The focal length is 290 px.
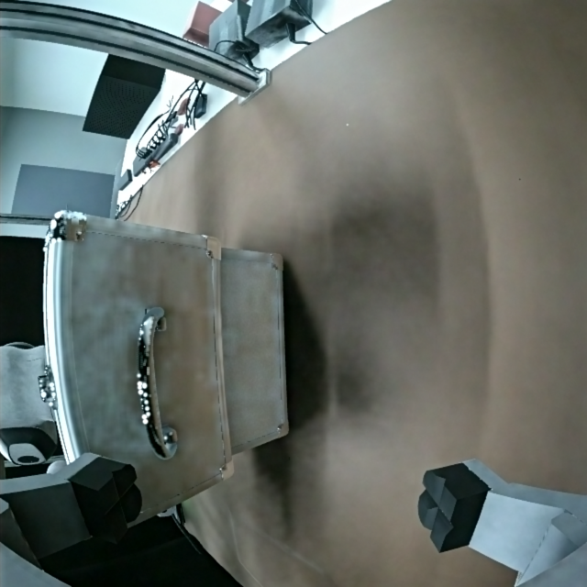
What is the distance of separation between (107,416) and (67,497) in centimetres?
15.4

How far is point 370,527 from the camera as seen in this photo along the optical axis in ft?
0.918

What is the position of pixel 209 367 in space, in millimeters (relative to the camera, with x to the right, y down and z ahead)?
(-76, 67, 254)

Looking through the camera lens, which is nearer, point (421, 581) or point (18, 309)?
point (421, 581)

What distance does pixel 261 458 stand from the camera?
427 mm

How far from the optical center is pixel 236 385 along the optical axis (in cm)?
32.1

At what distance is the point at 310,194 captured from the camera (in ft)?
1.173

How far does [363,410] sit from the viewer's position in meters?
0.300

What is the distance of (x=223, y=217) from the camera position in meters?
0.503

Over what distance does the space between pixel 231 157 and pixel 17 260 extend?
123.6 cm

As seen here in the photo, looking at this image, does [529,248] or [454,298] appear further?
[454,298]

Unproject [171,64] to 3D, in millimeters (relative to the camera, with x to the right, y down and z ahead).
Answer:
(-191, -359, 335)

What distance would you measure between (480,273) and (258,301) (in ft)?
0.803

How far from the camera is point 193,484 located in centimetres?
22.0

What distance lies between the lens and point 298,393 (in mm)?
370

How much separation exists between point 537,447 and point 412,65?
408 millimetres

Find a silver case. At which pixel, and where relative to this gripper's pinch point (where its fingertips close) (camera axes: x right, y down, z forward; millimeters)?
(177, 371), offset (-91, 12, 162)

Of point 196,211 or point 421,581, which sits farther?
point 196,211
